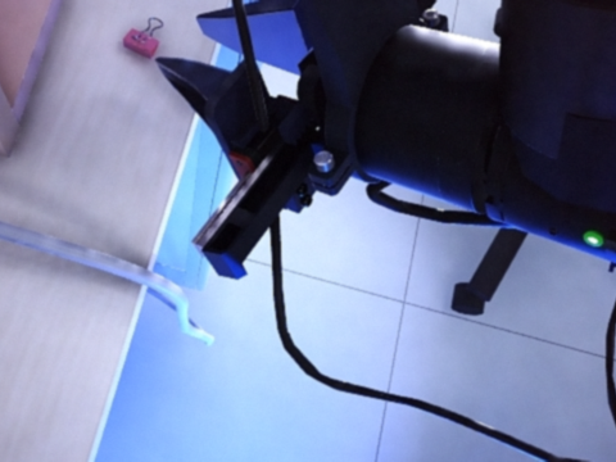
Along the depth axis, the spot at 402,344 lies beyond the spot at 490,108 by 0.898 meters.
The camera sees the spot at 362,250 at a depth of 1.138 meters.
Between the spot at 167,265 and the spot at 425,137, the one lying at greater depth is the spot at 167,265.
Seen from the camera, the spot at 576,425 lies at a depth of 1.121 meters.
